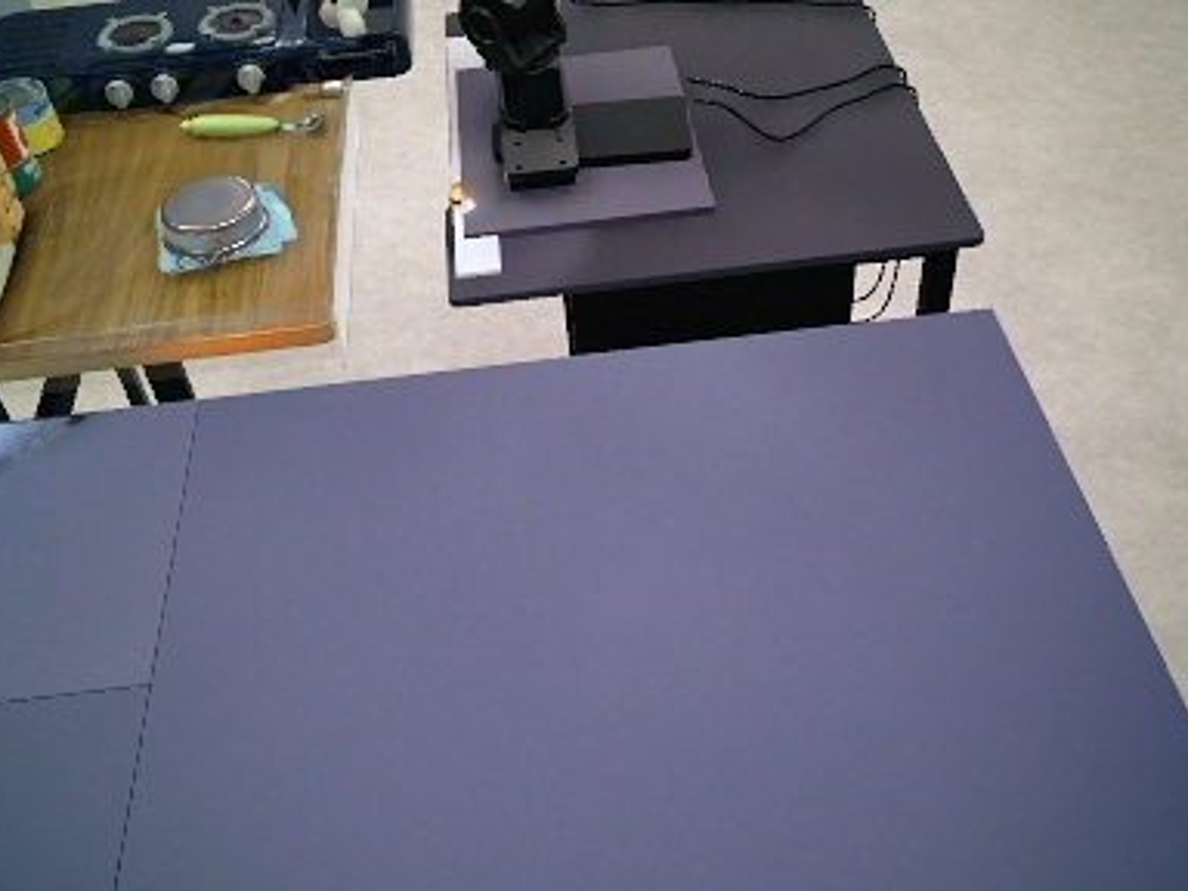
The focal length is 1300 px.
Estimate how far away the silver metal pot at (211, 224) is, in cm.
118.8
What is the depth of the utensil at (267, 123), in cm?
133.7
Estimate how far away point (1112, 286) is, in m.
2.13
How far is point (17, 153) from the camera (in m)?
1.27
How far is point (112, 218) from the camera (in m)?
1.25
